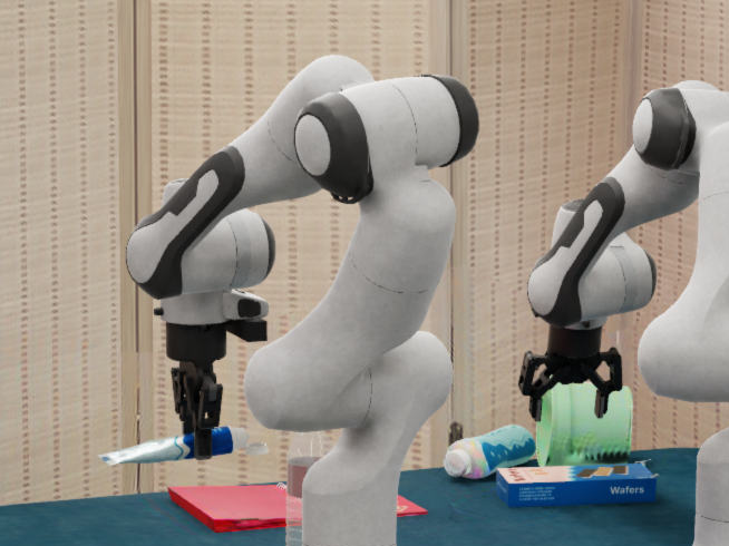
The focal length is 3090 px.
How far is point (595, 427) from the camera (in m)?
4.59
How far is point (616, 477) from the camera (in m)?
4.44
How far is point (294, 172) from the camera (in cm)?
352.1
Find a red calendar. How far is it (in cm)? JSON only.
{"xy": [242, 500], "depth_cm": 437.4}
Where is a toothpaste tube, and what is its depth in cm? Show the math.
Location: (181, 442)
Edge pixels: (98, 456), (193, 445)
Span in the image = √((193 − 98)² + (456 − 445)²) = 96 px
True span ≈ 11.9 cm
Depth = focal length × true span / span in the image = 3090 × 11.9 / 96 = 383.0 cm
